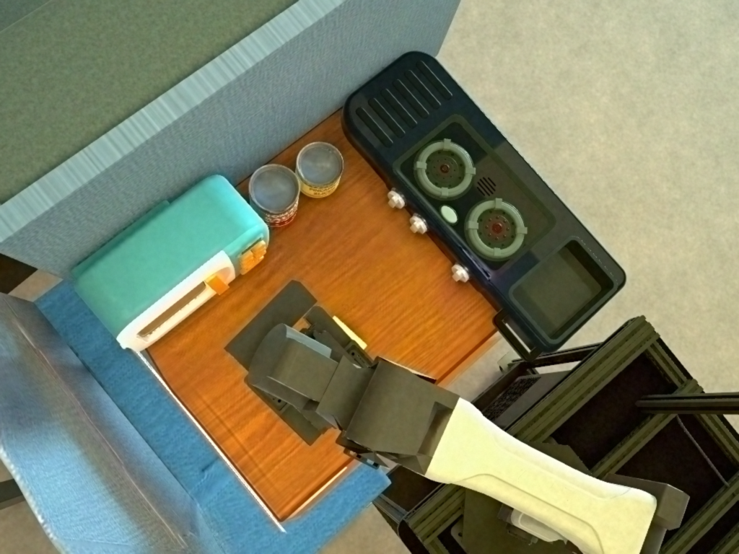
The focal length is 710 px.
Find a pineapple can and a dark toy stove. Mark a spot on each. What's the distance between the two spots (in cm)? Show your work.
Pineapple can: at (318, 160), depth ≈ 99.3 cm
Dark toy stove: at (505, 226), depth ≈ 101.9 cm
Gap in the image plane ≈ 27.9 cm
Depth gap = 101.9 − 99.3 = 2.6 cm
Distance = √(gap in the image plane² + depth gap²) = √(27.9² + 2.6²) = 28.0 cm
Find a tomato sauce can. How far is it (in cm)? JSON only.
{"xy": [282, 198], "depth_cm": 95.2}
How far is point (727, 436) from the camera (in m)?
1.07
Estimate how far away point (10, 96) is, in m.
0.69
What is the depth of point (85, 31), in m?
0.72
